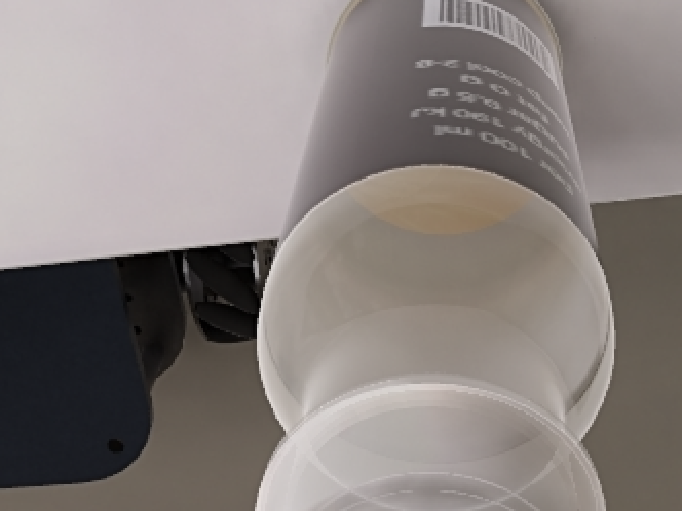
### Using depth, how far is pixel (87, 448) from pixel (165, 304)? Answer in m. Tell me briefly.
Pixel (87, 448) and pixel (165, 304) are 0.148 m apart.

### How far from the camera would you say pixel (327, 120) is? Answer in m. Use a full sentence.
From the look of it, pixel (327, 120) is 0.219 m from the camera.

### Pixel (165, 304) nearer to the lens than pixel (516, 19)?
No.

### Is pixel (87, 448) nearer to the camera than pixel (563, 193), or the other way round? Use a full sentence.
From the camera's viewpoint, the closer of pixel (563, 193) and pixel (87, 448) is pixel (563, 193).

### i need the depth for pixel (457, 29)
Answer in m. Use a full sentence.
Seen from the camera, pixel (457, 29) lies at a depth of 0.235 m.

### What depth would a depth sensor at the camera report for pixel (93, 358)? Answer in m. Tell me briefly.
From the lens, pixel (93, 358) is about 0.923 m away.

